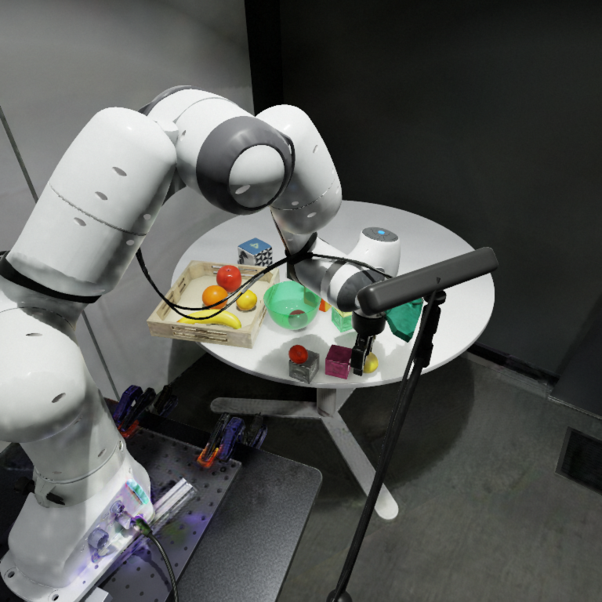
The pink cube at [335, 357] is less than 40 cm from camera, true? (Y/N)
N

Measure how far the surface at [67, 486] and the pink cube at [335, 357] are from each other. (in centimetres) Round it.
60 cm

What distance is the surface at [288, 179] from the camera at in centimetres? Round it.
51 cm

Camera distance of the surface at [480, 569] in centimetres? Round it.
139 cm

